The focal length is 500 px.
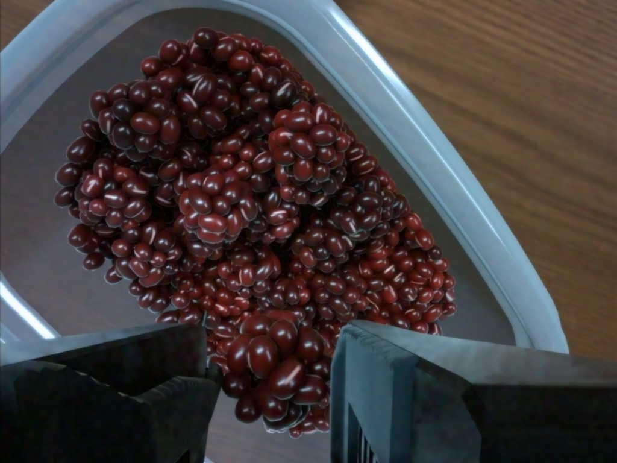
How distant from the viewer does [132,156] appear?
13.6 centimetres

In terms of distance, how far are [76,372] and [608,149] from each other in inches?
7.58

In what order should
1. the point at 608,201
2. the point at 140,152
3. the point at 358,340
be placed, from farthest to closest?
1. the point at 608,201
2. the point at 140,152
3. the point at 358,340

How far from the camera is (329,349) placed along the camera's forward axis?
0.181 m

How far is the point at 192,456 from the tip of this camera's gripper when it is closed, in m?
0.032

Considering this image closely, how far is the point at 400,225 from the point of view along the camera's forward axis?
0.165m

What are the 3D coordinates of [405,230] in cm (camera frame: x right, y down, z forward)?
(3.3, 0.0, 17.2)

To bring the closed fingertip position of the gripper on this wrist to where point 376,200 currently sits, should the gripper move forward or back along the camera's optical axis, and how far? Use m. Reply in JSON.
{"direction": "forward", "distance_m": 0.049}

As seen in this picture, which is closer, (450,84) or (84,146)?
(84,146)

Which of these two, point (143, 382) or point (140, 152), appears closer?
point (143, 382)

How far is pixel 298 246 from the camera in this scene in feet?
0.538

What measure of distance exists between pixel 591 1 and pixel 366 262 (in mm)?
112

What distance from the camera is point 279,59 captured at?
14.5cm

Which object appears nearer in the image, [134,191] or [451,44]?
[134,191]

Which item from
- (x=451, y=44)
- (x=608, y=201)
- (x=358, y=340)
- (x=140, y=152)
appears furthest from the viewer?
(x=608, y=201)

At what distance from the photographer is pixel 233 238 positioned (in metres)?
0.144

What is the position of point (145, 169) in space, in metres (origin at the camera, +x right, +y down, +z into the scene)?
(-0.047, -0.018, 0.147)

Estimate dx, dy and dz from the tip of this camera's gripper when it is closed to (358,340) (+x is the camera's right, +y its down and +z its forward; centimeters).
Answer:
(1.2, -1.1, -4.0)

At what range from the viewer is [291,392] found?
8.3cm

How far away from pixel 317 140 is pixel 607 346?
168mm

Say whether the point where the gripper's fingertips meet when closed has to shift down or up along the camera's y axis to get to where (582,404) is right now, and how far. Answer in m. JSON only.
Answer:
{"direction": "up", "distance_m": 0.016}

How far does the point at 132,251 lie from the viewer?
154 millimetres

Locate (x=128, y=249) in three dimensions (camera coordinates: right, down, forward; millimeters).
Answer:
(-54, 5, 151)

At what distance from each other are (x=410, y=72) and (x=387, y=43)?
0.50 inches

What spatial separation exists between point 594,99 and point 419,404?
0.176m

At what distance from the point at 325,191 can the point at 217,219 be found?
0.033 meters

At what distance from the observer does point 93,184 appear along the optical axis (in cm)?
14.2
